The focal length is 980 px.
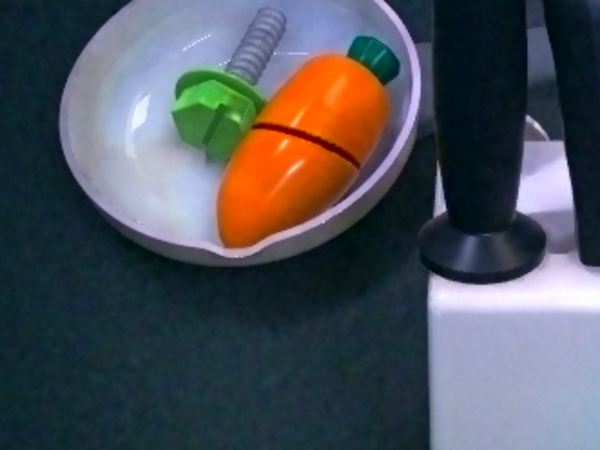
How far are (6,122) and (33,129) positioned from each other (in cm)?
1.1

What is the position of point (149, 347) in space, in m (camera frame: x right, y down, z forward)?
(-0.046, 0.038, 0.322)

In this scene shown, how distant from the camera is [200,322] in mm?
324

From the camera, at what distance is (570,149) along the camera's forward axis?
15.5 centimetres

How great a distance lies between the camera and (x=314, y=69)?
31.4cm

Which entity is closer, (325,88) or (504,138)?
(504,138)

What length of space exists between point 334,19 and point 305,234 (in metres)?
0.099

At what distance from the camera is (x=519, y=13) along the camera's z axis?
0.148 metres

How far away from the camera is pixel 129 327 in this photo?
0.327m

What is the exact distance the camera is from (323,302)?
31.9cm

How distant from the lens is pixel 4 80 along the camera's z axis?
0.386 m

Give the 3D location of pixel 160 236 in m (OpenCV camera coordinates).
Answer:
(-0.041, 0.003, 0.303)

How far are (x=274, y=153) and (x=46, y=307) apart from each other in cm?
9.4

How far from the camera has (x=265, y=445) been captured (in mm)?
300

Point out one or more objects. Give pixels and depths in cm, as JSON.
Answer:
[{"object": "toy sharpening steel", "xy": [486, 244], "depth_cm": 16.5}]

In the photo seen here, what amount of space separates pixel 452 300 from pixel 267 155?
0.148 meters
